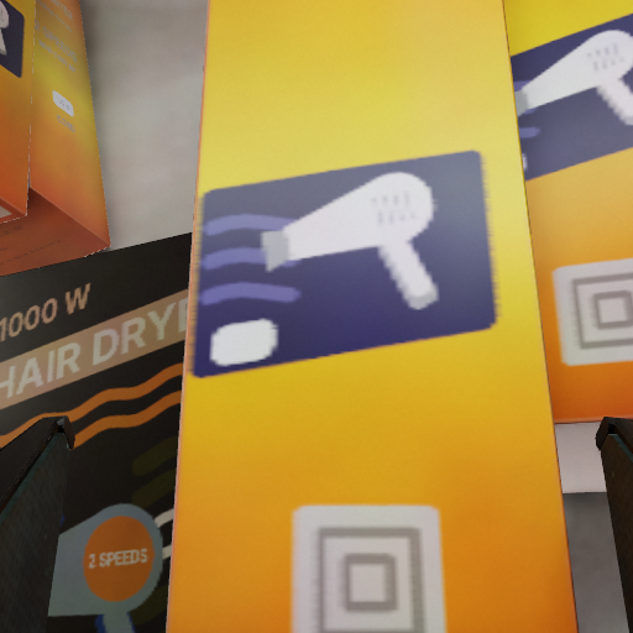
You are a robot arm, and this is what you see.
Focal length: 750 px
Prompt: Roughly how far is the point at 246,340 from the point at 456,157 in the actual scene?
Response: 4.7 centimetres

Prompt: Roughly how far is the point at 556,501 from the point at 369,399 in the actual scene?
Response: 3.0 centimetres

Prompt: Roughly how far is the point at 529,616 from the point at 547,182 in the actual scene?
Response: 9.0 centimetres

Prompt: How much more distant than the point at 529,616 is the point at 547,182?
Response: 5.7 centimetres

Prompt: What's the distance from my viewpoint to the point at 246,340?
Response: 11.3 centimetres

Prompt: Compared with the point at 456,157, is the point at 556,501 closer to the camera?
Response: yes

